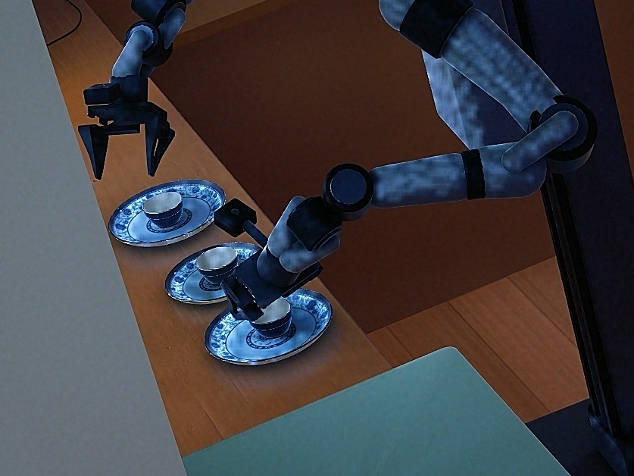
The range from the camera to the bowl at (166, 202) is 13.5 feet.
The camera is separated from pixel (33, 317) by 7.3 feet.
Pixel (123, 65) sits 13.3 feet from the camera.
Between pixel (5, 170) and pixel (287, 410), the one lying at greater depth is pixel (287, 410).
Seen from the camera, pixel (376, 361) lies at a depth of 11.9 feet.
Along the camera's viewing axis, pixel (429, 20) is 11.7 feet out.
